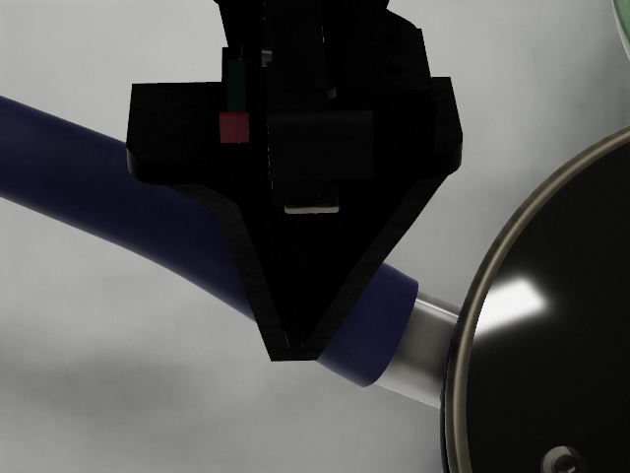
What's the range from the camera to the point at (31, 124)? Roughly is fine. 37 cm
please estimate depth for the point at (14, 235)
Roughly is fine. 46 cm
How far does the point at (232, 316) lie from the point of view of this shot? Roughly is fine. 45 cm
